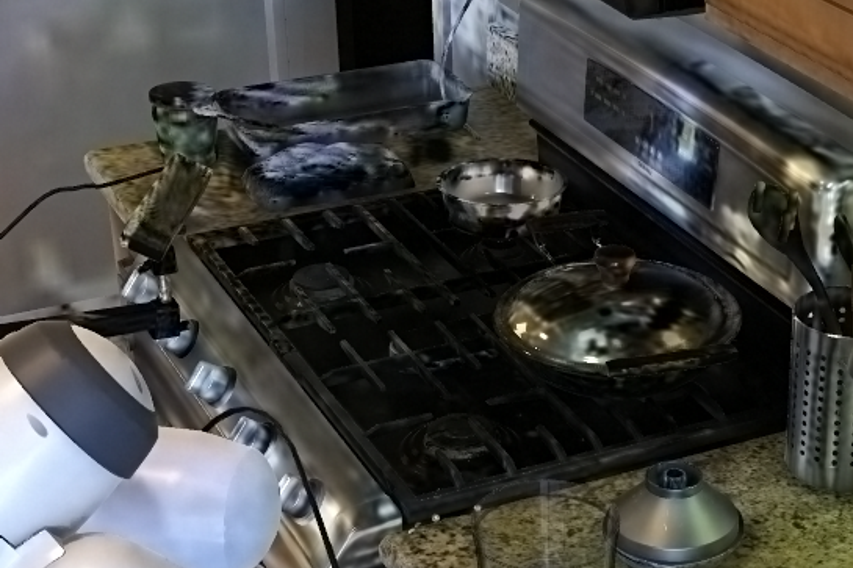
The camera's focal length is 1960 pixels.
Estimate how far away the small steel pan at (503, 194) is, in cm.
252.5
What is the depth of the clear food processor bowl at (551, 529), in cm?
176.1
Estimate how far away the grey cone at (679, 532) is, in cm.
189.2
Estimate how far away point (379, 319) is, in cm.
230.7
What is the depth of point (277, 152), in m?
2.760
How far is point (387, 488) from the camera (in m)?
2.016
